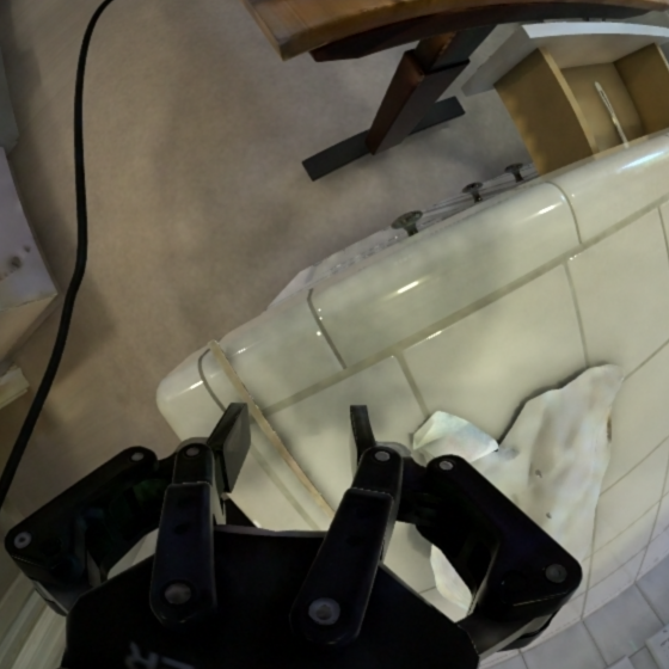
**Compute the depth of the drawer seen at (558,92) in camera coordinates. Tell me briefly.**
21.5 centimetres.

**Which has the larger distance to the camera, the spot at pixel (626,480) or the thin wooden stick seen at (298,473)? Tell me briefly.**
That's the spot at pixel (626,480).

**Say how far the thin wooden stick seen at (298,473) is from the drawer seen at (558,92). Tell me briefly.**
About 39.2 centimetres.

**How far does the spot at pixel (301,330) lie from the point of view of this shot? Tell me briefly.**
The depth is 16.2 centimetres.

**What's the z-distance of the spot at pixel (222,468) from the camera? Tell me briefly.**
It's roughly 10.7 centimetres from the lens.

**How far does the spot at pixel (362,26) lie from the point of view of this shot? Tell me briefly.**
It's 18.7 centimetres away.

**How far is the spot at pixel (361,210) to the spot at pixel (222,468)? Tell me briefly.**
They're about 102.7 centimetres apart.

